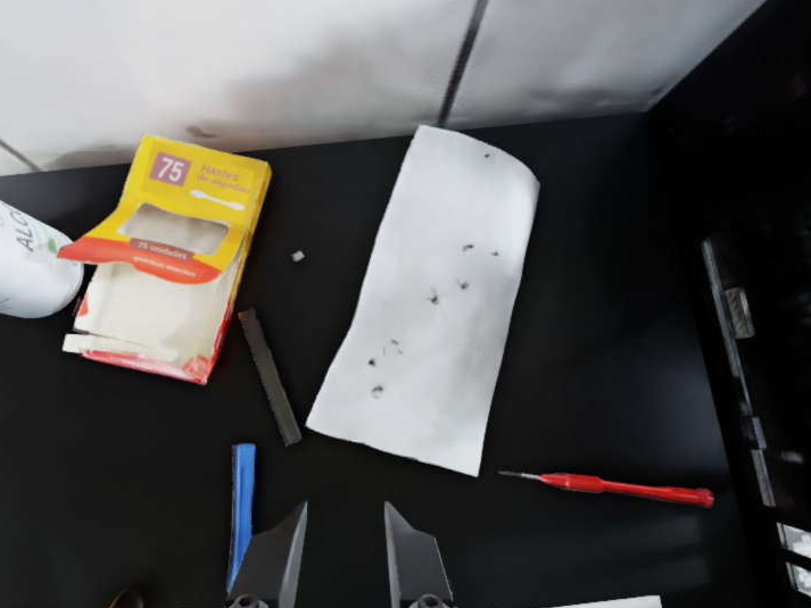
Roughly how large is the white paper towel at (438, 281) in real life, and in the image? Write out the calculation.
Physical size ≈ 19.1 cm
Edges: (390, 453), (479, 141)
Size in the image = √((479 - 390)² + (453 - 141)²) = 324 px
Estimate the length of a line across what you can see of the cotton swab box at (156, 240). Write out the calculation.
Physical size ≈ 14.7 cm
Edges: (120, 366), (185, 142)
Size in the image = √((185 - 120)² + (366 - 142)²) = 233 px
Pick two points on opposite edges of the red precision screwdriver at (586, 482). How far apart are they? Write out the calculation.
Physical size ≈ 12.4 cm
Edges: (498, 471), (714, 499)
Size in the image = √((714 - 498)² + (499 - 471)²) = 218 px
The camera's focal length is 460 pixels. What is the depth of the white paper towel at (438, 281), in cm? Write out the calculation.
Distance from the camera = focal length × physical size / size in the image = 460 × 19.1 / 324 = 27.1 cm
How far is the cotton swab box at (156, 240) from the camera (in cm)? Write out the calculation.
Distance from the camera = focal length × physical size / size in the image = 460 × 14.7 / 233 = 29.0 cm
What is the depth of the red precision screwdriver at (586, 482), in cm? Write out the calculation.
Distance from the camera = focal length × physical size / size in the image = 460 × 12.4 / 218 = 26.2 cm
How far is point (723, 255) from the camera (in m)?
0.268
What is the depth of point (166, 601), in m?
0.270
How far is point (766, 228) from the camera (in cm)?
23.9
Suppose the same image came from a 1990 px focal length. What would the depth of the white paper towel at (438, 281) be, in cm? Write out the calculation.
Distance from the camera = focal length × physical size / size in the image = 1990 × 19.1 / 324 = 117.3 cm
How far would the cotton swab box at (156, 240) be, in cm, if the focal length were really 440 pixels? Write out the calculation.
Distance from the camera = focal length × physical size / size in the image = 440 × 14.7 / 233 = 27.8 cm
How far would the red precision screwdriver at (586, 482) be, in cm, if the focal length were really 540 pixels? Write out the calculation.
Distance from the camera = focal length × physical size / size in the image = 540 × 12.4 / 218 = 30.7 cm
